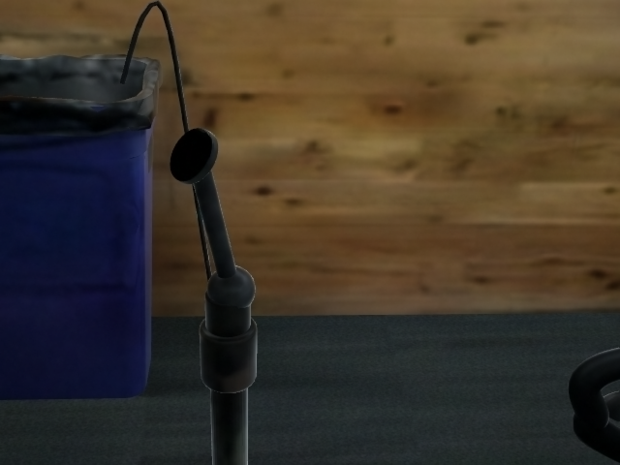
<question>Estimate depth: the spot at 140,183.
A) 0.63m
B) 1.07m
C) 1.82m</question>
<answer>C</answer>
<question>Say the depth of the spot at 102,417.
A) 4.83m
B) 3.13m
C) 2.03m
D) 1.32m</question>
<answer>C</answer>
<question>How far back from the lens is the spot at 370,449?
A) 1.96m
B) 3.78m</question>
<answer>A</answer>
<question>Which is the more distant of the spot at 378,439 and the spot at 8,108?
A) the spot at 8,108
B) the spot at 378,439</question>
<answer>B</answer>
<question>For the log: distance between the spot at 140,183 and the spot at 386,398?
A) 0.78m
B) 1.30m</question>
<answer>A</answer>
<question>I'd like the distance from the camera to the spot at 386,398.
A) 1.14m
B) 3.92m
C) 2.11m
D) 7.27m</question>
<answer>C</answer>
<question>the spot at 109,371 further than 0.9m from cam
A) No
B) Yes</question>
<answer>B</answer>
